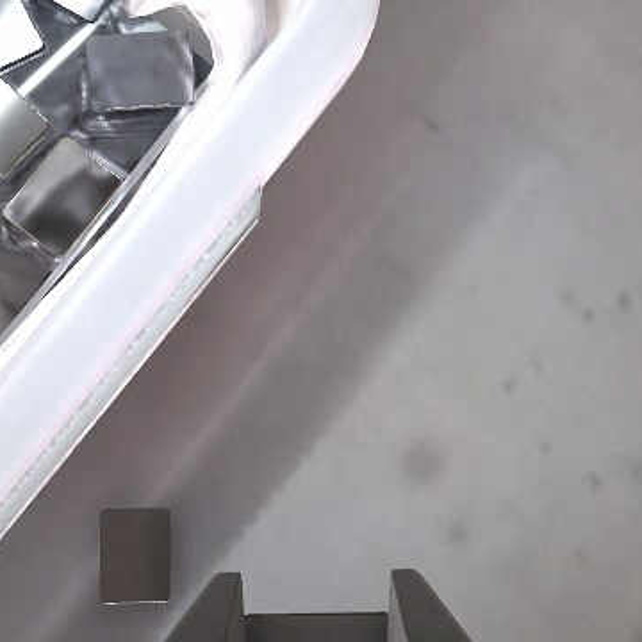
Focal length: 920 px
Give the two-axis move, ignoring depth, that centers the gripper on the shiny rectangular plate @ (40,213). In inches, please.
2.0 inches to the left and 0.8 inches up.
Estimate depth: the shiny rectangular plate @ (40,213). In inches, please.
Looks like 6.6 inches.
The small dark plate @ (132,560) is on the left or the right of the end effector?
Looks like left.
Tell me how far into the scene the small dark plate @ (132,560) sits, measured from the camera. In inches, please.
Estimated at 7.1 inches.
